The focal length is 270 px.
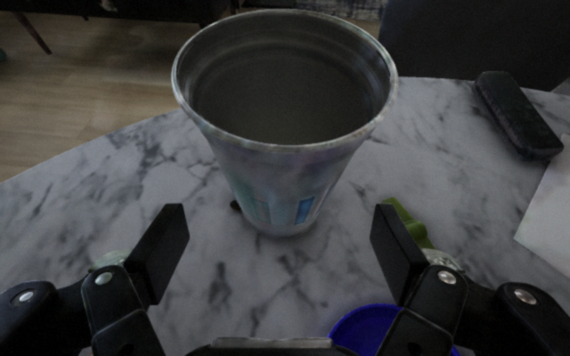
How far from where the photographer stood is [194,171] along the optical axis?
239 mm

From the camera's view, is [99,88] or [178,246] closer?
[178,246]

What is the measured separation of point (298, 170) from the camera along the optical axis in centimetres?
10.7

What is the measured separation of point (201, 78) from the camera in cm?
13.9

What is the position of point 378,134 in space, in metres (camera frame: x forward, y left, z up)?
(0.260, -0.091, 0.042)

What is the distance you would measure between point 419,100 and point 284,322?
0.255 meters

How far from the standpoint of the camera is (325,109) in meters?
0.174

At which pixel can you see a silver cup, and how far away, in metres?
(284, 168), 0.106 metres

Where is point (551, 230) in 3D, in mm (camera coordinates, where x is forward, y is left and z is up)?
(201, -201, -39)

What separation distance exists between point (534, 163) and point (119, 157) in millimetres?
376

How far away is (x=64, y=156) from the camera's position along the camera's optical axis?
250mm

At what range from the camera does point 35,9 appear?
4.416ft

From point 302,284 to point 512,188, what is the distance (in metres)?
0.195

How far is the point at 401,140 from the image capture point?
256 millimetres

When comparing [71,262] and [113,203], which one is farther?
[113,203]

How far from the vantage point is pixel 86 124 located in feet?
4.332

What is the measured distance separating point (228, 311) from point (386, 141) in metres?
0.199
